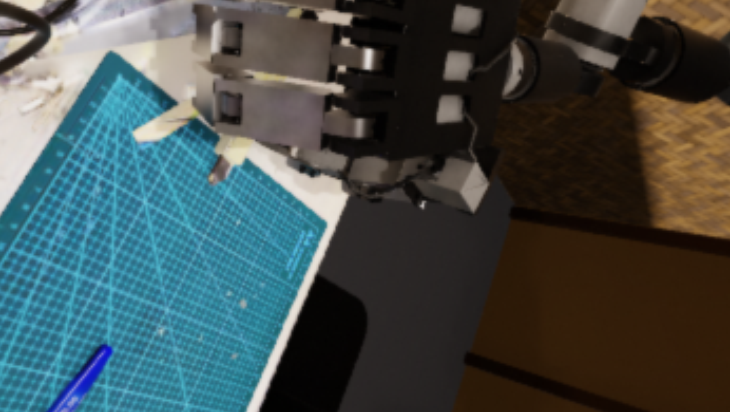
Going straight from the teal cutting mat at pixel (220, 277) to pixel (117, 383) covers 0.09m.
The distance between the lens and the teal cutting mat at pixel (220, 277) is 0.38m.
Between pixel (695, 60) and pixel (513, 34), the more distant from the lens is pixel (695, 60).
